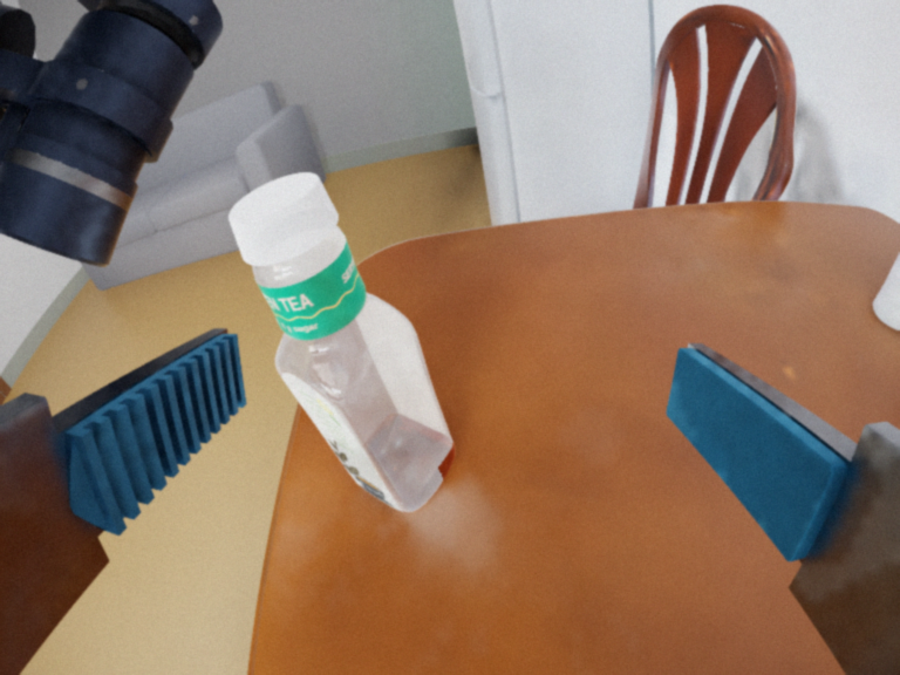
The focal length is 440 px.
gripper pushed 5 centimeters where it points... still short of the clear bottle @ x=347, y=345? Yes
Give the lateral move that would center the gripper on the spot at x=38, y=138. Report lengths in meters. Left 0.167 meters
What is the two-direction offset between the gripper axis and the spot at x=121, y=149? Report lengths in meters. Left 0.144 meters, then up 0.070 meters
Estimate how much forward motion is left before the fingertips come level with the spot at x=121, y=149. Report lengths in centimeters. 7.1 centimeters
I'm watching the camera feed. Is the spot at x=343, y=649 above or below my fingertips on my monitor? Below
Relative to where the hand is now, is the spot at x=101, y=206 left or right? Left
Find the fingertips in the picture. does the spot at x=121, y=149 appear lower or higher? Higher
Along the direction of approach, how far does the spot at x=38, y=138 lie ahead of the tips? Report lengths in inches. 1.5 inches
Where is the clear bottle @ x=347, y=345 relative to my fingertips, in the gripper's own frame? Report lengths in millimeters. Left 47 millimeters, then down 23 millimeters, then forward 92 millimeters
